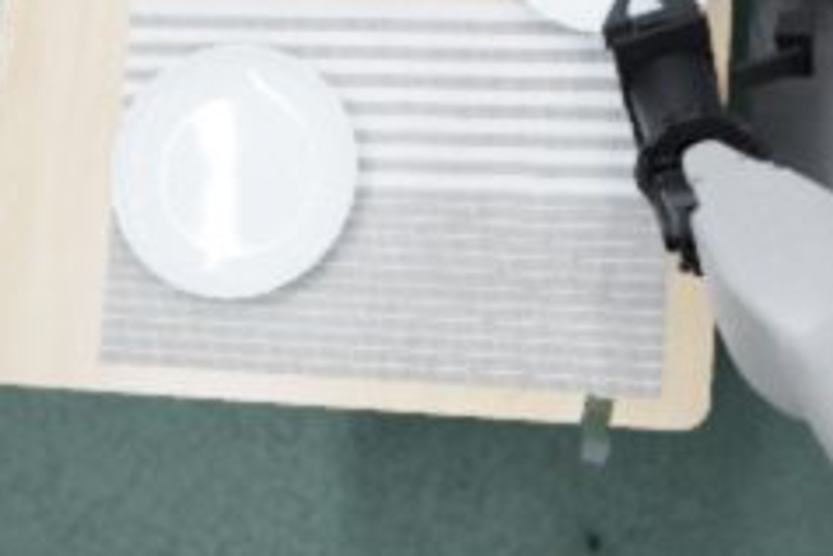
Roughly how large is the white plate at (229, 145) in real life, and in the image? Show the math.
True size ≈ 20.0 cm
Edges: (234, 45), (234, 296)
Apparent size = 296 − 45 = 251 px
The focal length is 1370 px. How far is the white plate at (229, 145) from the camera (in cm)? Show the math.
Distance = focal length × true size ÷ apparent size = 1370 × 20.0 ÷ 251 = 109.2 cm
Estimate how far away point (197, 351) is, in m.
1.082
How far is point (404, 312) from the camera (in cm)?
105.6
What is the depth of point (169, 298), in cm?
109.0
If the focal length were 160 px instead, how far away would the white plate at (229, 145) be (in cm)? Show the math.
Distance = focal length × true size ÷ apparent size = 160 × 20.0 ÷ 251 = 12.7 cm
